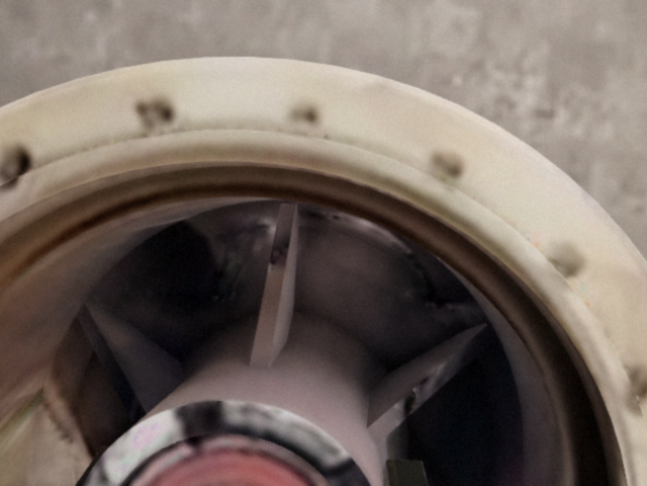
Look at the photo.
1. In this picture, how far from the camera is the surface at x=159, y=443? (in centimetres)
12.4 centimetres.
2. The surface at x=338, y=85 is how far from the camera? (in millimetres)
133 millimetres.
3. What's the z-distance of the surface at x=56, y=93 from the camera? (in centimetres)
13.2 centimetres.
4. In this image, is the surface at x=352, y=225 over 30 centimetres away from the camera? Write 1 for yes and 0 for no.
0
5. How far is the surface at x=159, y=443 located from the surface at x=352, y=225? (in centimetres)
8.6 centimetres.
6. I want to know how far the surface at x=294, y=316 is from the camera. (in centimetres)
19.6 centimetres.
